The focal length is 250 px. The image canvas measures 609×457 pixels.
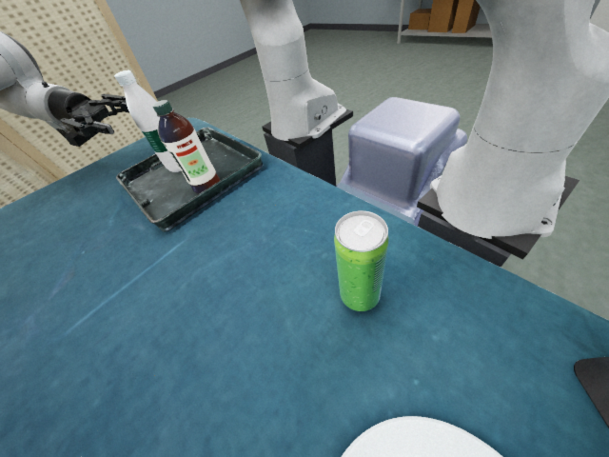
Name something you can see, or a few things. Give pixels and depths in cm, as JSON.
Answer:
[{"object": "black tray", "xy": [162, 192], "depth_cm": 61.2}, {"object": "green can", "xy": [369, 234], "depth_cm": 25.8}, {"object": "dark brown bottle", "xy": [172, 134], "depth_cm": 47.5}]

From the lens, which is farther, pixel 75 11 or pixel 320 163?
pixel 75 11

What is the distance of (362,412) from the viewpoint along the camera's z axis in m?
0.28

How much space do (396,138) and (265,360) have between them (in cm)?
51.2

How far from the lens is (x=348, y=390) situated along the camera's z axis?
29.4 centimetres

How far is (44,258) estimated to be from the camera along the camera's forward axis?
20.76 inches

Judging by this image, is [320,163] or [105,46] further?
[105,46]

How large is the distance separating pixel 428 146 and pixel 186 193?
555mm

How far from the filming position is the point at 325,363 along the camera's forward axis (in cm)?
31.7

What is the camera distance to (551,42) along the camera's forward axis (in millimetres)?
223

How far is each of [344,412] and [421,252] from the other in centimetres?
24.6

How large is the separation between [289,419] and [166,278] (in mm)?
304

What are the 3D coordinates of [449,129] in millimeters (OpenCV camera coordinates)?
(338, -231, 589)

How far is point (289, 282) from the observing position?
400 millimetres

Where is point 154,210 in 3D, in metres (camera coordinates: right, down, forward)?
(-0.338, -0.040, 0.570)

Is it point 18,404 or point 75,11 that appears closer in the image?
point 18,404

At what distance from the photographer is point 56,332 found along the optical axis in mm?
406

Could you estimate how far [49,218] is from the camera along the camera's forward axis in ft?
2.03
